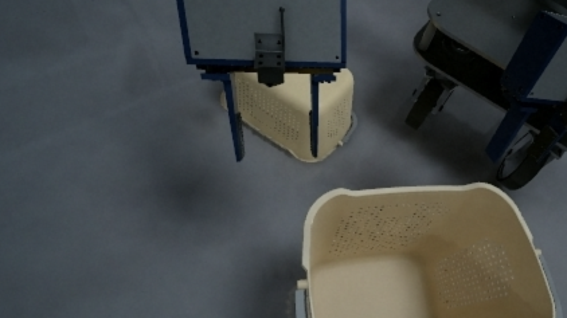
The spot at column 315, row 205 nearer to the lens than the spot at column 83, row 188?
Yes

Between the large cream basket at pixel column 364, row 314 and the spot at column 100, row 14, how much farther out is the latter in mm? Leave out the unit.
450

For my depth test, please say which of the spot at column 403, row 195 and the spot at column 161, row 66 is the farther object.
spot at column 161, row 66

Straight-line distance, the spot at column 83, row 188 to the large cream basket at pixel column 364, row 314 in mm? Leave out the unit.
630

